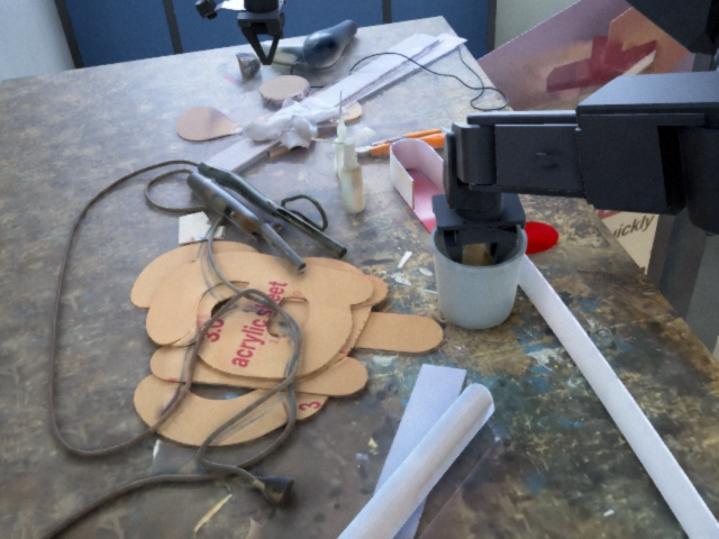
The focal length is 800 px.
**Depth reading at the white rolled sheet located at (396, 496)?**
78.0cm

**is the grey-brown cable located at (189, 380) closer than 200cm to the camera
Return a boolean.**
True

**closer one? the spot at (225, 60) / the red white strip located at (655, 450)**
The red white strip located at (655, 450)

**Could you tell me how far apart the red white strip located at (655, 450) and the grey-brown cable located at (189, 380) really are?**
52.3cm

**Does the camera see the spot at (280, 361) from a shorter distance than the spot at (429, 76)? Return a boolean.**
True

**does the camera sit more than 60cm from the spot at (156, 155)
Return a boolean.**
True

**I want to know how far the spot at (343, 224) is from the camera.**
120.3cm

